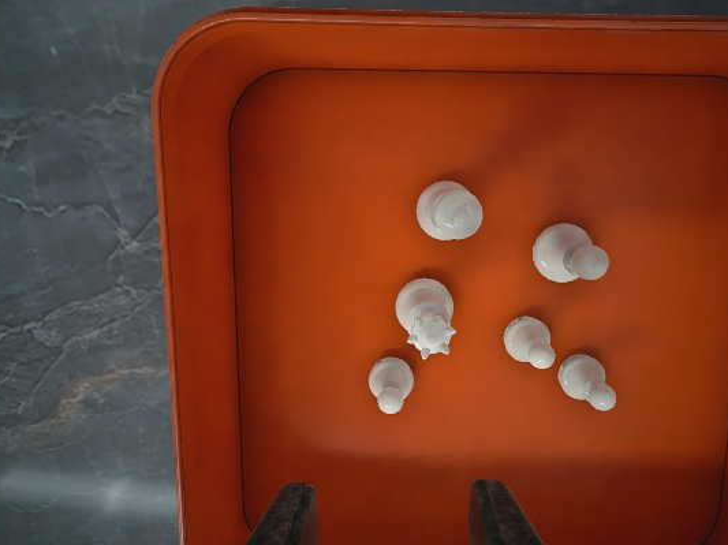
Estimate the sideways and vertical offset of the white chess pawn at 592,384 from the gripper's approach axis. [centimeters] Right by 7 cm / down by 2 cm.
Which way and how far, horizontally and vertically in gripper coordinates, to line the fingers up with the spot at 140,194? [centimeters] Left by 9 cm / up by 3 cm.
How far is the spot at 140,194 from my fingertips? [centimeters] Roughly 14 cm.
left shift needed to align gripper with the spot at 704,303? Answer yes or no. No.
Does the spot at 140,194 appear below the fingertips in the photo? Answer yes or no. No.
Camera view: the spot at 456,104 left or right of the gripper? Right.
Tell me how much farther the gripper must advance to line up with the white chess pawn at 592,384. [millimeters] Roughly 61 mm.
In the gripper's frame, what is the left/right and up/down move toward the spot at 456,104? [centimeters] Right by 2 cm / up by 6 cm.
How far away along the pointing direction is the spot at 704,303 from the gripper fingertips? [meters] Roughly 0.08 m.
